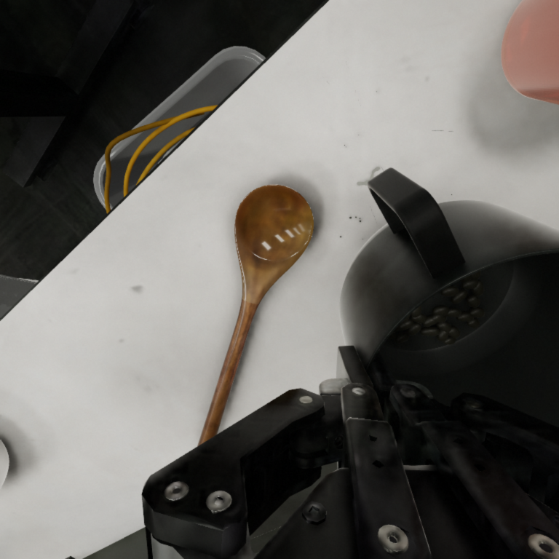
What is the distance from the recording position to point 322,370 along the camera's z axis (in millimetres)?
288

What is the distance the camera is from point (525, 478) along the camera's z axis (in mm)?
106

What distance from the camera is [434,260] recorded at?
128mm

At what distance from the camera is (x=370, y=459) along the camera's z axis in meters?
0.082

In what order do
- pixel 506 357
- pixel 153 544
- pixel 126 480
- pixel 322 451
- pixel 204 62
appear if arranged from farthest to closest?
pixel 204 62 → pixel 126 480 → pixel 506 357 → pixel 322 451 → pixel 153 544

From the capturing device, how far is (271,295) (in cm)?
26.1

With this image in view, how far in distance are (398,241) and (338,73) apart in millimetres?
102

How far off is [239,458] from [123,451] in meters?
0.310

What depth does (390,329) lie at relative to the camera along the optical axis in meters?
0.134

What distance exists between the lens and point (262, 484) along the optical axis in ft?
0.324

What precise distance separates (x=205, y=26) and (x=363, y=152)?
943 millimetres

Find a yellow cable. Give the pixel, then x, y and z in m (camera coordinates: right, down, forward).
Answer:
[175,119], at (-0.116, -0.178, 0.405)

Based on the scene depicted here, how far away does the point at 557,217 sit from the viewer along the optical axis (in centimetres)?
22.7

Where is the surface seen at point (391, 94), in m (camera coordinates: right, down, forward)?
(0.063, -0.103, 0.202)

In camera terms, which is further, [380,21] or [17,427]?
[17,427]

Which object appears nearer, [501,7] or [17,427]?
[501,7]

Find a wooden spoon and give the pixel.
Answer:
(261, 242)

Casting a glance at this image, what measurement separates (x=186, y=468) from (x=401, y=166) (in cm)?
19.9

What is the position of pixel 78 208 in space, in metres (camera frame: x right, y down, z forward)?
(-0.639, -0.225, 1.153)
